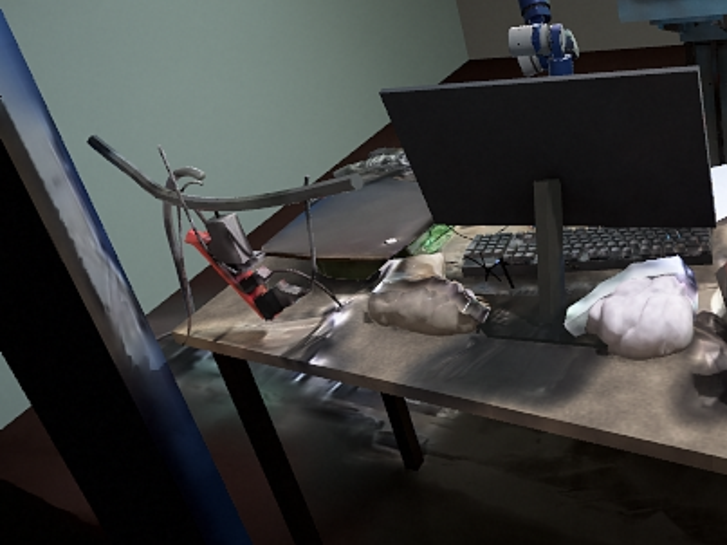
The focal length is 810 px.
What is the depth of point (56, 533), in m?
2.252
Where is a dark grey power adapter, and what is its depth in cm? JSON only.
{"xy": [235, 244], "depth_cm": 131.9}
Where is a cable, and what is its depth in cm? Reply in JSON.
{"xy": [204, 203], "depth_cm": 128.2}
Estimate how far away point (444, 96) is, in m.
1.251
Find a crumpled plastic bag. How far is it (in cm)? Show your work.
Position in the image: (423, 291)
Edge pixels: (377, 282), (492, 306)
Apparent span = √((492 - 377)² + (306 - 282)²) = 117 px
True span ≈ 21.2 cm
Distance = focal length · true span / apparent span = 810 · 21.2 / 117 = 146.8 cm
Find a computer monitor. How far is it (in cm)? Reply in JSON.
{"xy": [657, 132], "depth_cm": 116.6}
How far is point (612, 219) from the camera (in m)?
1.310
